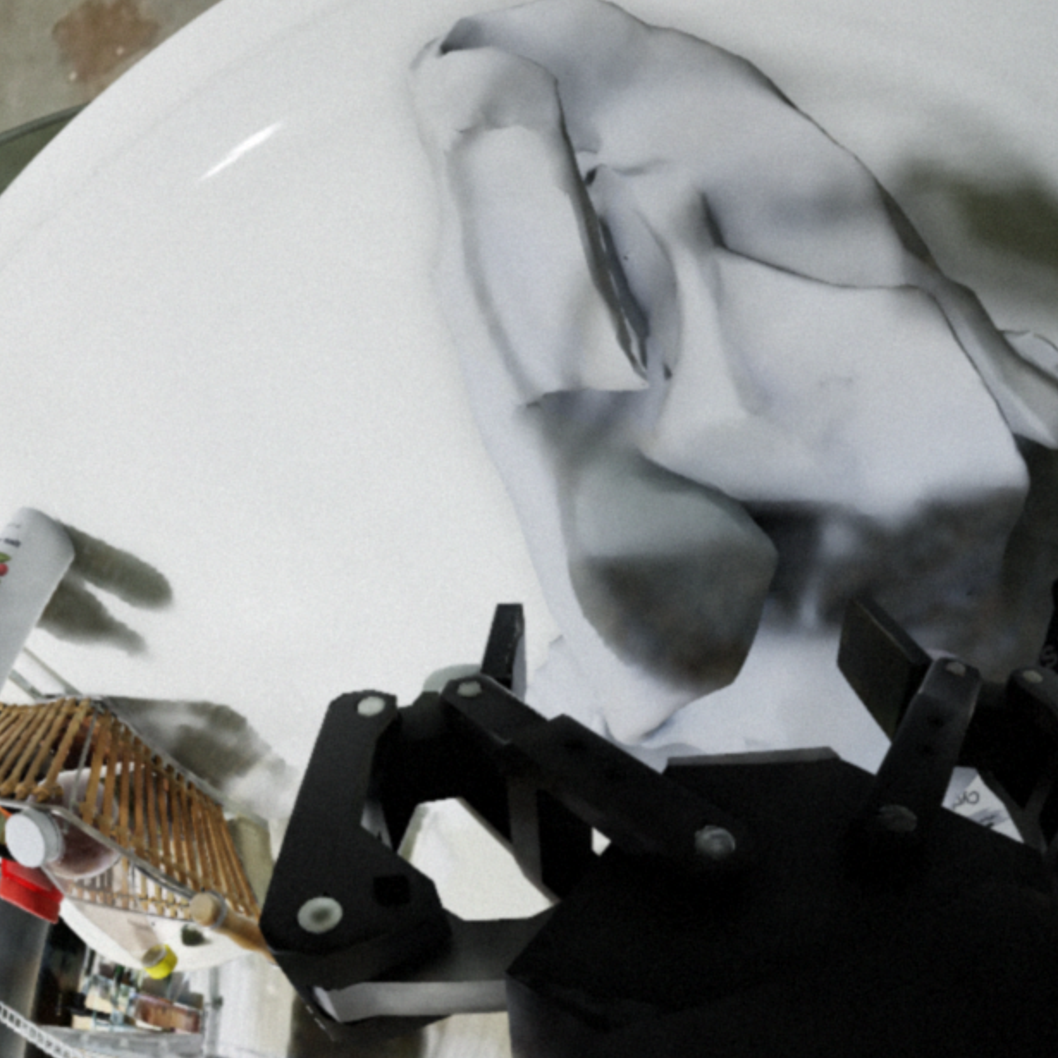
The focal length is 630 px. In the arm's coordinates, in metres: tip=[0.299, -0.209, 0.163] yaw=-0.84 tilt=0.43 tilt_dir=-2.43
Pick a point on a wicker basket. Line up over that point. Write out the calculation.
Wicker basket: at (59, 725)
Going straight down, the gripper lands at: (659, 467)
Offset right in the picture ≈ -0.362 m
Offset up in the picture ≈ -0.154 m
Picture right, in the arm's axes = (cos(yaw), sin(yaw)) = (cos(-0.84), sin(-0.84)) = (0.667, -0.745)
Picture up, in the arm's axes = (-sin(yaw), cos(yaw)) = (0.745, 0.667)
Move = offset right × picture right + offset up × picture up = -0.362 × (0.667, -0.745) + (-0.154) × (0.745, 0.667) = (-0.356, 0.167) m
Target = tip + move = (0.299, -0.209) + (-0.356, 0.167) = (-0.057, -0.042) m
Length of the move = √((-0.356)² + 0.167²) = 0.393 m
Lined up already (within 0.02 m)? 0.393 ≥ 0.02, so no
